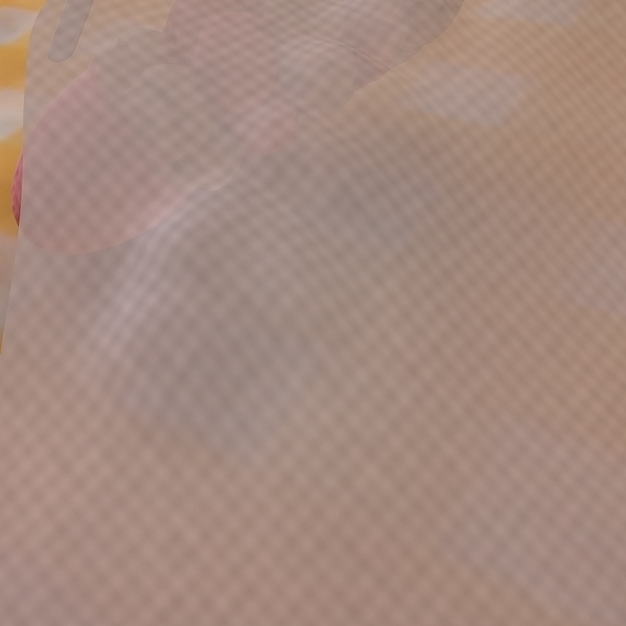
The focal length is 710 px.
estimated depth of point (14,209) ... 4.9 inches
point (21,173) distance from viewpoint ... 4.6 inches
line length point (16,210) to point (19,178) ... 0.3 inches
point (16,210) range from camera ... 4.8 inches
point (17,179) depth from viewpoint ... 4.6 inches
